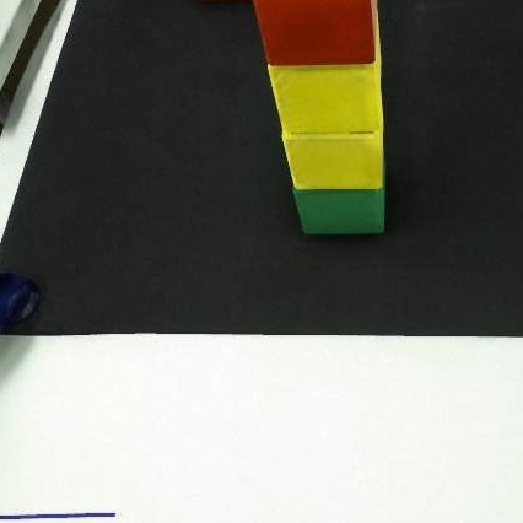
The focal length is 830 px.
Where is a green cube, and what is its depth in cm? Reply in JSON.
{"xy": [341, 219], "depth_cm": 49.2}
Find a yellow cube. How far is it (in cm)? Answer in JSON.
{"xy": [351, 163], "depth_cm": 44.2}
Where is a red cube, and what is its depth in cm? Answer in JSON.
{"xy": [308, 5], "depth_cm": 34.7}
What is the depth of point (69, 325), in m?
0.49
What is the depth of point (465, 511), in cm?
42.2
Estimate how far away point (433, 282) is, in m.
0.49
